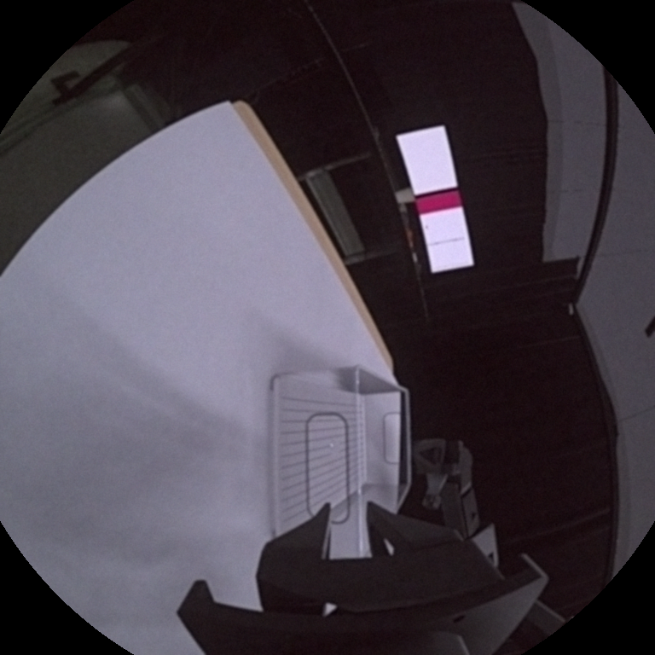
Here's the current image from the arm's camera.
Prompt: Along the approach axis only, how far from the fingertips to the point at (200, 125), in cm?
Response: 1.3 centimetres

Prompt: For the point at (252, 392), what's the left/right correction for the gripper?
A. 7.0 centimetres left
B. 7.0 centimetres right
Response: A

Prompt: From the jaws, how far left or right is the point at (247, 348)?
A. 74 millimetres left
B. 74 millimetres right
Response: A

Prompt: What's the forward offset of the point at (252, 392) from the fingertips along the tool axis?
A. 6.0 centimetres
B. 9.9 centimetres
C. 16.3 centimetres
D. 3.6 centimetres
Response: A

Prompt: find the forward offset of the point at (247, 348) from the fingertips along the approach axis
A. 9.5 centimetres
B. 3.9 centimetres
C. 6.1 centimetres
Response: C

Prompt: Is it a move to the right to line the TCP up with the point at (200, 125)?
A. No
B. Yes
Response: A

